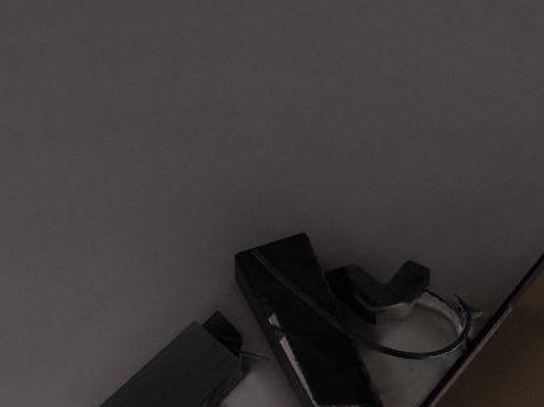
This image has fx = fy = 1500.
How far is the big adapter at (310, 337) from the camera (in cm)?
150.0
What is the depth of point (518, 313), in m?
1.447
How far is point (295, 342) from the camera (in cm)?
141.0
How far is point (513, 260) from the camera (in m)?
1.504
